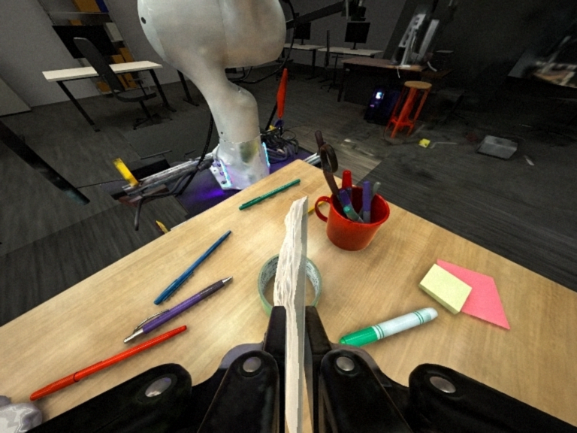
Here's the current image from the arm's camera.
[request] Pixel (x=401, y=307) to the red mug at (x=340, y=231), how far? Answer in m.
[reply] 0.134 m.
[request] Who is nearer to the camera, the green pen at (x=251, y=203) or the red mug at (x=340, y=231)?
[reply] The red mug.
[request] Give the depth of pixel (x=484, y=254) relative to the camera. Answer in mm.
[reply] 306 mm.
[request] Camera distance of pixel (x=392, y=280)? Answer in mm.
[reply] 276 mm.
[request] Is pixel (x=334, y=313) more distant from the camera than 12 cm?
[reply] Yes.
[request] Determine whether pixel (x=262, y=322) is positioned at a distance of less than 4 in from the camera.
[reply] No.
